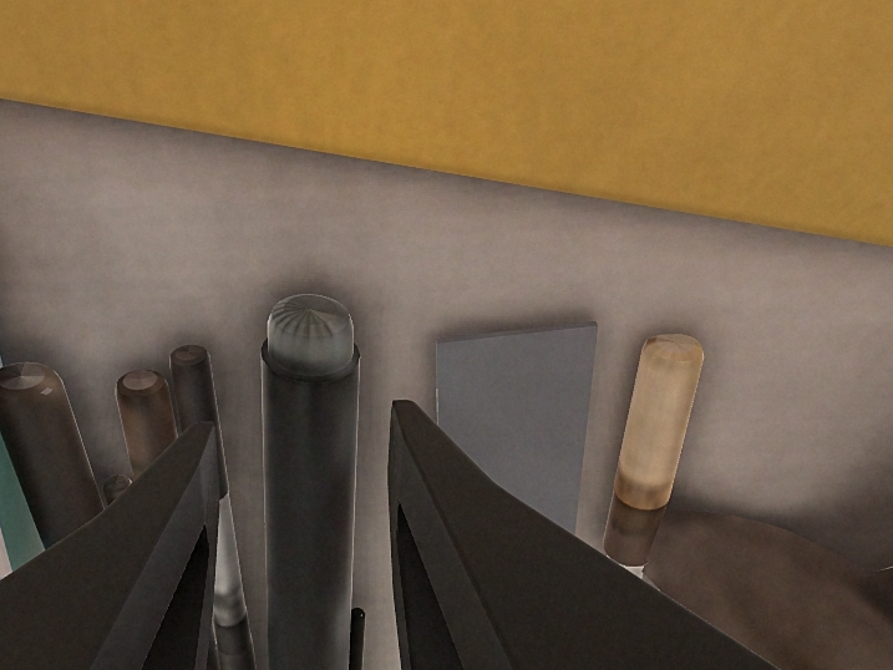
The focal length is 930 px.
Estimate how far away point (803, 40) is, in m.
0.107
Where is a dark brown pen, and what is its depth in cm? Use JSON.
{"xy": [19, 396], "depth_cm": 14.3}
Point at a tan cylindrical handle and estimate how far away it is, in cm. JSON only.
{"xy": [648, 470], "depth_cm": 15.5}
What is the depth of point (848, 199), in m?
0.118
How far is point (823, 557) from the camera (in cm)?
16.3
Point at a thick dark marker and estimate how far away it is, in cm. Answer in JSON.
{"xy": [307, 487], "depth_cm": 14.8}
